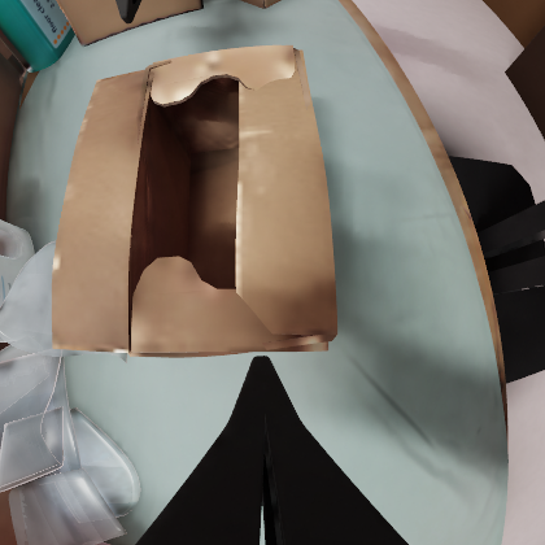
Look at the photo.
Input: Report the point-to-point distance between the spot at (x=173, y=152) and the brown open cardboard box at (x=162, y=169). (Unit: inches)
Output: 1.5
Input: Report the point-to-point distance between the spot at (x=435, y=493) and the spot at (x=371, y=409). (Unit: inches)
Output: 6.1
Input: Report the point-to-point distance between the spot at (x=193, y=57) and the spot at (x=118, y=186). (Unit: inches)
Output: 4.5
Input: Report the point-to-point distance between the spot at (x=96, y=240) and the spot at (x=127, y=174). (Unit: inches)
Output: 1.8
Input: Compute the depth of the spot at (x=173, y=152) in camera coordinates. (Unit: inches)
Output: 10.1
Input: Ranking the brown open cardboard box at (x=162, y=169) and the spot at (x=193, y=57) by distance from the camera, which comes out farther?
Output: brown open cardboard box at (x=162, y=169)
